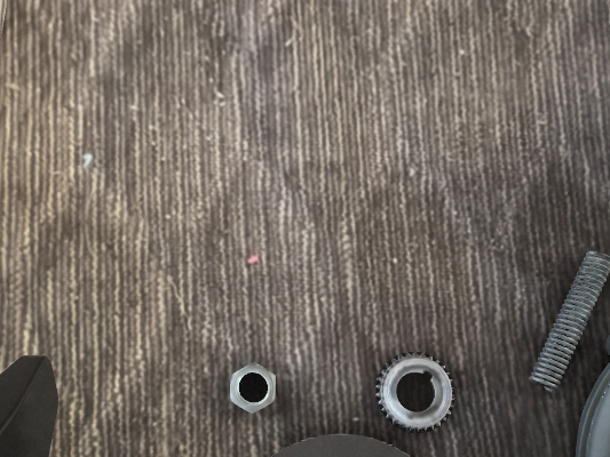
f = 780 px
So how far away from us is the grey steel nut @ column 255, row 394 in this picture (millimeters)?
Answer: around 339 millimeters
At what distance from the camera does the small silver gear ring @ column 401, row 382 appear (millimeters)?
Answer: around 339 millimeters
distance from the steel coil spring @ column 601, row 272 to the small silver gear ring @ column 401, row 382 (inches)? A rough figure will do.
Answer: around 4 inches
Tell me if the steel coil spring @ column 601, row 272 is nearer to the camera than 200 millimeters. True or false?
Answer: false
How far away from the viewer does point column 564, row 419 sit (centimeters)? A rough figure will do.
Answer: around 34 centimeters
